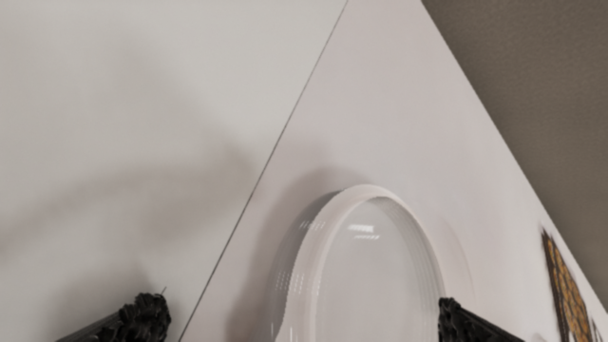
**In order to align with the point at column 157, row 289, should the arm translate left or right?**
left

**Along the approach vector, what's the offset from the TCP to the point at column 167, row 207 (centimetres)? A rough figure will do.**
roughly 3 centimetres

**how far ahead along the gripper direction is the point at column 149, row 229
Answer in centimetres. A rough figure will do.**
roughly 2 centimetres

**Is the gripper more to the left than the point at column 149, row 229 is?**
no

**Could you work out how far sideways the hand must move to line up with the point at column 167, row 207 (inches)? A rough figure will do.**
2 inches to the left

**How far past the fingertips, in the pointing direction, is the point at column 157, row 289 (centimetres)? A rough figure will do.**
roughly 1 centimetre

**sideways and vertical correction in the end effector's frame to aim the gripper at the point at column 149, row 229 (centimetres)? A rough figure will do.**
6 centimetres to the left, 2 centimetres up

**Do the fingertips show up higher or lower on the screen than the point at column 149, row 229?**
lower

